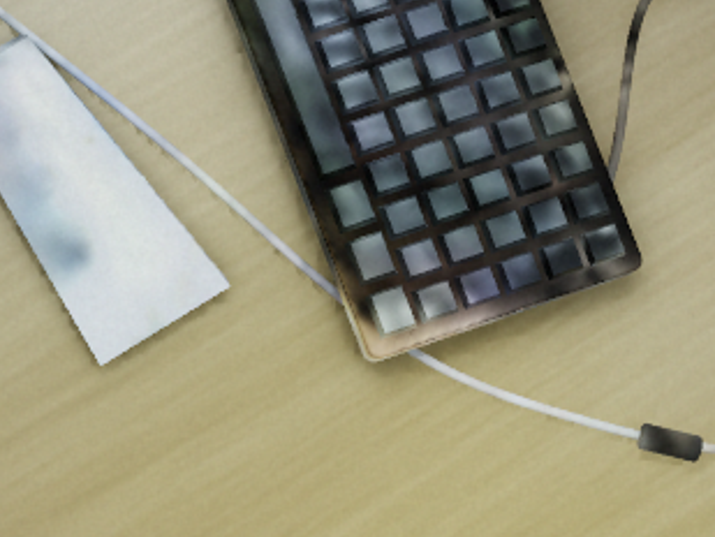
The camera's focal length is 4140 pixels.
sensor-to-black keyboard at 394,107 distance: 1.81 metres
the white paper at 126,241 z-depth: 1.80 metres
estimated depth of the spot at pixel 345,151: 1.80 metres
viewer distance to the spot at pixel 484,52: 1.81 metres
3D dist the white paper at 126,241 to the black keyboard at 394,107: 0.13 metres
